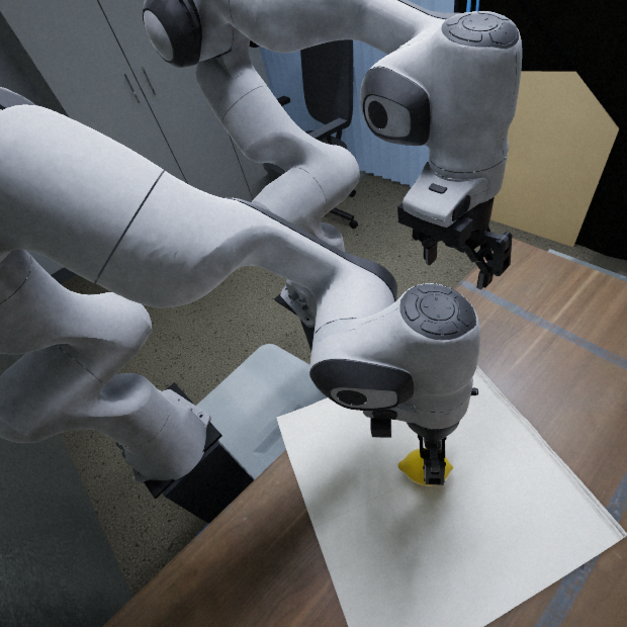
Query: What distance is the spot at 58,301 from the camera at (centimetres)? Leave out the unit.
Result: 48.8
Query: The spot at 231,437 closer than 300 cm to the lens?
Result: Yes
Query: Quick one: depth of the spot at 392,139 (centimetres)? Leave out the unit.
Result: 45.8
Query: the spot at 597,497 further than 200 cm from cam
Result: No
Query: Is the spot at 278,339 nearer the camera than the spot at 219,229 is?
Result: No
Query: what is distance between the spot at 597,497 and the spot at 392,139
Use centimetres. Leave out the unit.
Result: 65.1
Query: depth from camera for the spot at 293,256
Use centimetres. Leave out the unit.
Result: 42.9
